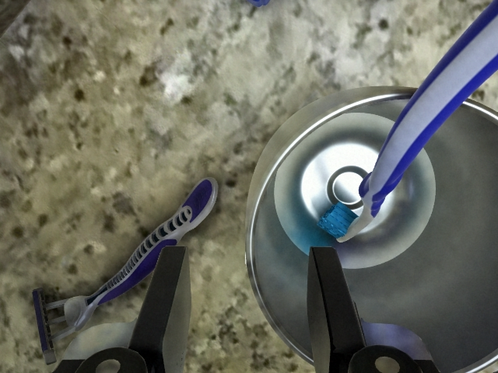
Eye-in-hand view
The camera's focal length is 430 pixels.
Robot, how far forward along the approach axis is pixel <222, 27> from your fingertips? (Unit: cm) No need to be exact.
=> 13 centimetres
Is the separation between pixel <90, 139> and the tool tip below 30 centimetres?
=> yes
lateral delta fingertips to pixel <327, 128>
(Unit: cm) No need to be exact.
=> right by 4 centimetres
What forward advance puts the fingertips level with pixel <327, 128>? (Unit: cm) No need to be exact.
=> 9 centimetres
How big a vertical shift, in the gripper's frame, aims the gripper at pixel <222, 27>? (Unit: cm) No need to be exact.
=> up by 6 centimetres
